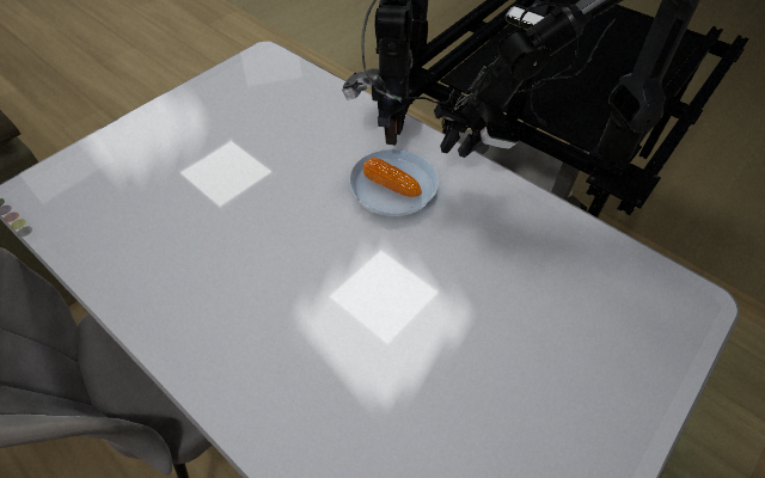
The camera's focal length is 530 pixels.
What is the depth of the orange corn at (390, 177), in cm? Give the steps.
Physical size ≈ 13.3 cm
Edges: (363, 164), (421, 193)
Size in pixels = sqrt((421 - 363)^2 + (193 - 164)^2) = 65 px
Distance = focal length * physical size / size in pixels = 530 * 13.3 / 65 = 108.4 cm
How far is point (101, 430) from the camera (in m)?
0.771
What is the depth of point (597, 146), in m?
1.142
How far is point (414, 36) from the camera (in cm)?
129.8
